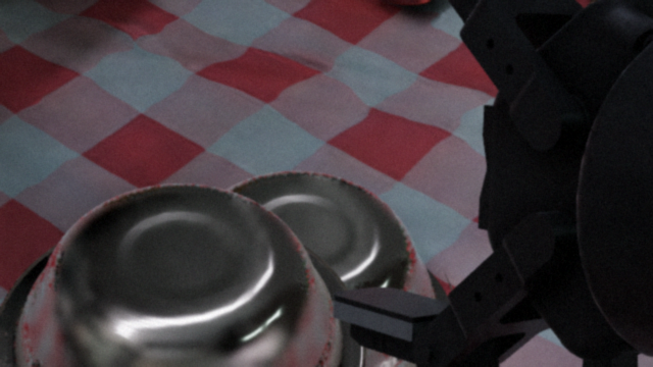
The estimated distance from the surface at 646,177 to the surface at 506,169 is 7.0 centimeters.
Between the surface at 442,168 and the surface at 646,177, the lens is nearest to the surface at 646,177.
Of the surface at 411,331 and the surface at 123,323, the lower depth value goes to the surface at 411,331.
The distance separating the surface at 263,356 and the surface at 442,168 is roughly 21.5 centimeters.
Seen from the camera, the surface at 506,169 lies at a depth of 34.9 centimeters.
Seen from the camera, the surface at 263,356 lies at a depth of 47.0 centimeters.
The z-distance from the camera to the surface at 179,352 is 46.0 centimeters.
